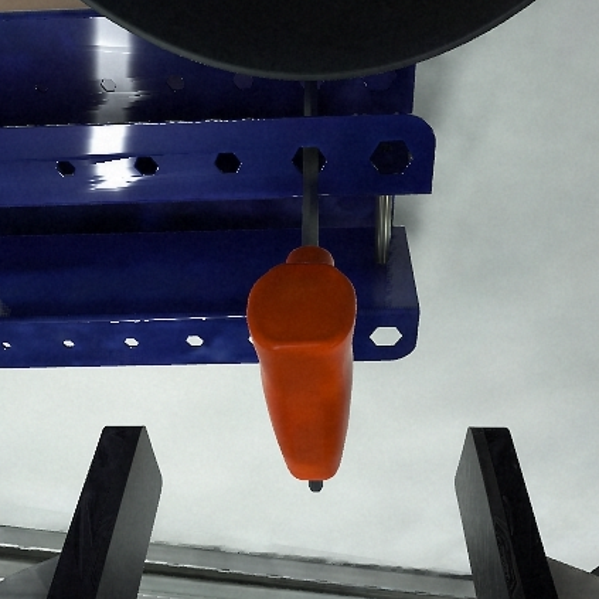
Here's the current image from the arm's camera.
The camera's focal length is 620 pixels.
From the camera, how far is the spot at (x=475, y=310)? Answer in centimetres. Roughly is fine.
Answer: About 31 cm
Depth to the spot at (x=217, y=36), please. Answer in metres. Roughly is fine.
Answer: About 0.16 m
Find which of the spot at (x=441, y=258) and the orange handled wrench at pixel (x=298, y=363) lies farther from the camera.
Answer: The spot at (x=441, y=258)
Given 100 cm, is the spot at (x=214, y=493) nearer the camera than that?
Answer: Yes
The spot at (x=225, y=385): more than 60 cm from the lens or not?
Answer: No
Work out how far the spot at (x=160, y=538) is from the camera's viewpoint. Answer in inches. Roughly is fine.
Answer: About 19 in
